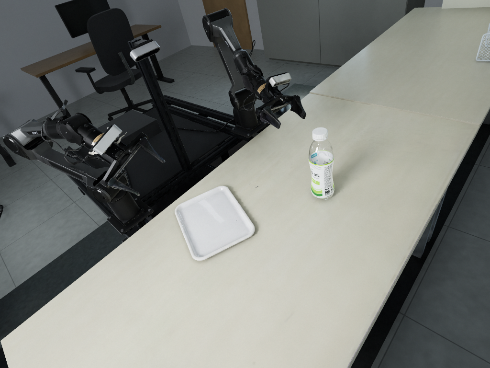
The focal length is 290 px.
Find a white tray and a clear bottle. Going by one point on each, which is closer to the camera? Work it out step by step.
White tray: pixel (206, 223), depth ~ 91.1 cm
Clear bottle: pixel (317, 157), depth ~ 78.8 cm
Depths: 78.8 < 91.1
Closer to the camera: clear bottle
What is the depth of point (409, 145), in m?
1.002
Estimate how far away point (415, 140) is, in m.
1.014
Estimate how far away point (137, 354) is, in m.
0.654
